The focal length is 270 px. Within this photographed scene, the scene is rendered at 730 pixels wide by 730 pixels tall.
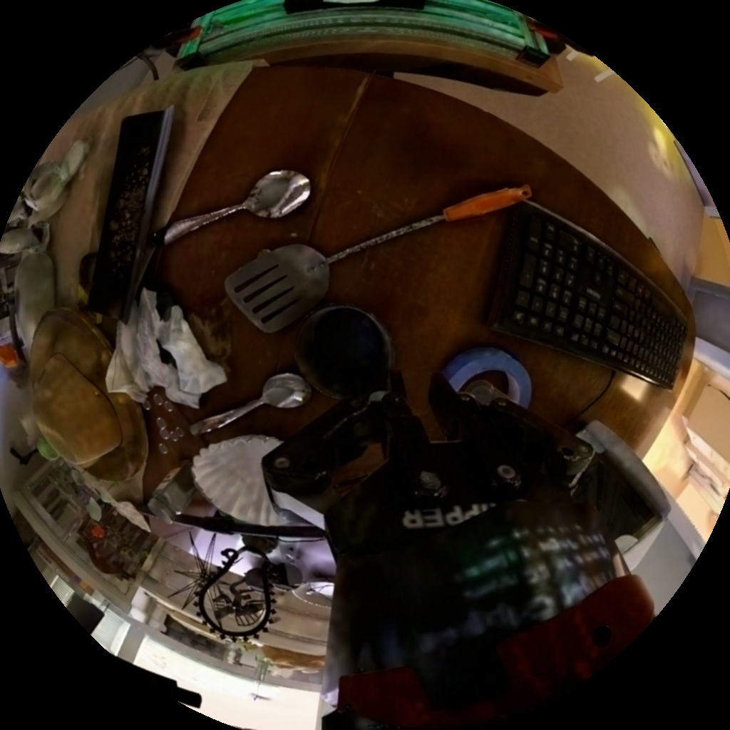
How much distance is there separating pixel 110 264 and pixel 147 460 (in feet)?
1.149

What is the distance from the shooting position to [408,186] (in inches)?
8.01

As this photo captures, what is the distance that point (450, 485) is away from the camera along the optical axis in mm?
75

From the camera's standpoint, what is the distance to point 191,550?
488 millimetres

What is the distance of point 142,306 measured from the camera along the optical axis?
224mm

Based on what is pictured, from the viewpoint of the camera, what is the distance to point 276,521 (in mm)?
289

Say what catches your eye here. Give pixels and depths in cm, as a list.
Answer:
- slotted spatula (309, 272): 22.9 cm
- black keyboard (618, 328): 22.2 cm
- small square container (170, 502): 26.4 cm
- metal spoon (270, 194): 20.6 cm
- black curved pan (145, 167): 17.0 cm
- wide-brimmed hat (78, 393): 22.7 cm

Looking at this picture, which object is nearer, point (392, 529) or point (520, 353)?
point (392, 529)

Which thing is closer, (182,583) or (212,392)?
(212,392)

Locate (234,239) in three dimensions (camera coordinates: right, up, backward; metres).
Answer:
(-0.132, 0.126, -0.225)

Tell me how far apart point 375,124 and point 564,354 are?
1.064 ft

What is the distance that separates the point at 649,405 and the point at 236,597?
796 millimetres

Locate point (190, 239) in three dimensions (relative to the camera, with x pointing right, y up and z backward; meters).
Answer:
(-0.190, 0.136, -0.223)

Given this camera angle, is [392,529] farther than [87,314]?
No

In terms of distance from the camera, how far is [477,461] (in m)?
0.081

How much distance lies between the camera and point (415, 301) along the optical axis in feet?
0.801

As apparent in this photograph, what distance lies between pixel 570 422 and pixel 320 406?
0.343 m

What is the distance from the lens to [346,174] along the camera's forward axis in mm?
201
